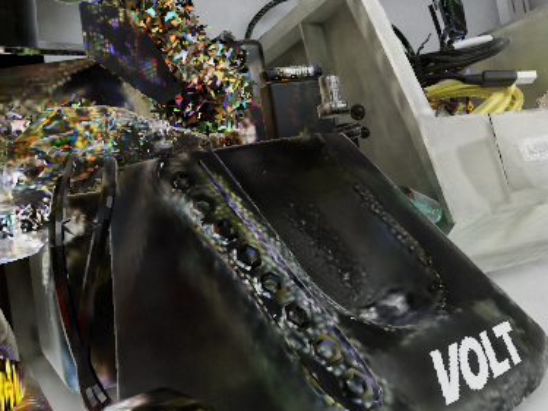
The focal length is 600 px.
- How much distance lies between the black cable at pixel column 463, row 50 and point column 85, row 398, point to point?
[A] 84.7 centimetres
[B] 30.0 centimetres
[C] 50.4 centimetres
- [B] 30.0 centimetres
- When you look at this photo, can you tell me which of the two, point column 27, row 405 or the black cable at pixel column 463, row 50, is positioned farther away from the camera that took it?
[A] point column 27, row 405
[B] the black cable at pixel column 463, row 50
- [B] the black cable at pixel column 463, row 50
- In this picture, how far from the camera is point column 18, row 170?
[A] 9.9 centimetres
[B] 19.9 centimetres
- [B] 19.9 centimetres
- If you measured from the camera, how much farther would point column 493, row 253 be than point column 124, row 402?
[A] 8.6 centimetres
[B] 4.3 centimetres
[C] 16.9 centimetres
[D] 2.2 centimetres
- [C] 16.9 centimetres
- Could you estimate how far point column 85, row 398 is from the camera?
[A] 75.2 centimetres
[B] 35.8 centimetres
[C] 17.0 centimetres
[D] 8.1 centimetres
- [C] 17.0 centimetres
